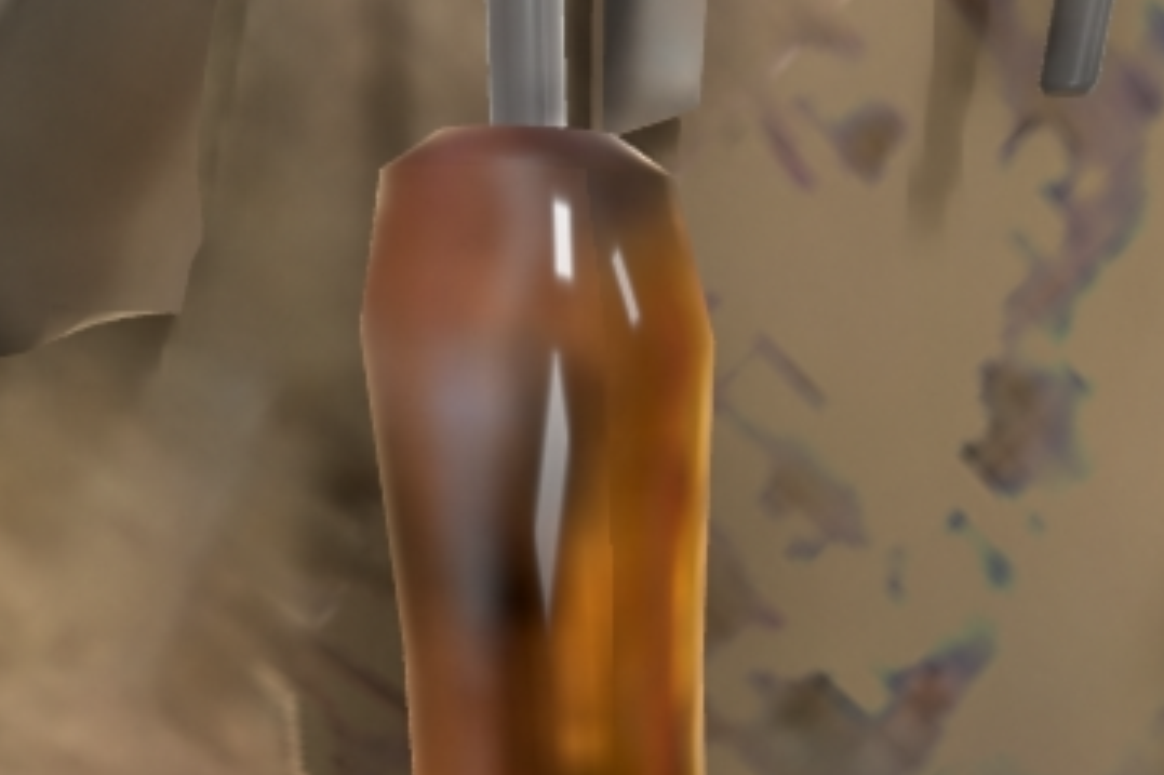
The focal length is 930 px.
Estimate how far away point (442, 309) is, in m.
0.064
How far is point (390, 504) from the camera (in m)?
0.074
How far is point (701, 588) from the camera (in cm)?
7.6
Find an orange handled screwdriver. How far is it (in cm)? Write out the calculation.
Pixel: (552, 659)
Opposite edges: (373, 414), (712, 391)
Apparent span = √((712 - 373)² + (414 - 391)²) = 340 px
Real span ≈ 2.6 cm
Distance = focal length · real span / apparent span = 930 · 2.6 / 340 = 7.1 cm
